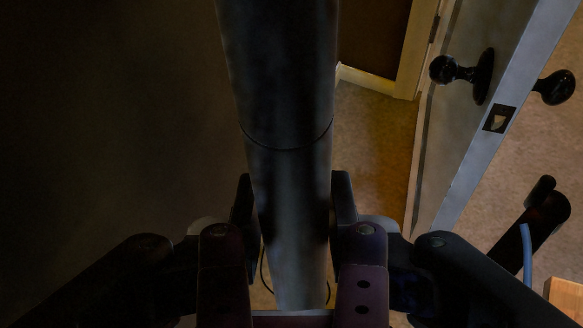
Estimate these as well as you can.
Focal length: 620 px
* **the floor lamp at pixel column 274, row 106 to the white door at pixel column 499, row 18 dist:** 73.6 cm
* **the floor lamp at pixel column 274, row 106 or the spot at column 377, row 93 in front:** The floor lamp at pixel column 274, row 106
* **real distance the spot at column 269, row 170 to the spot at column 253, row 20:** 5.1 cm
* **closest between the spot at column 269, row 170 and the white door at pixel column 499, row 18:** The spot at column 269, row 170
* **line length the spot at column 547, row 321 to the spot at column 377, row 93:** 169.4 cm
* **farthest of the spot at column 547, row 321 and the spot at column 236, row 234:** The spot at column 236, row 234
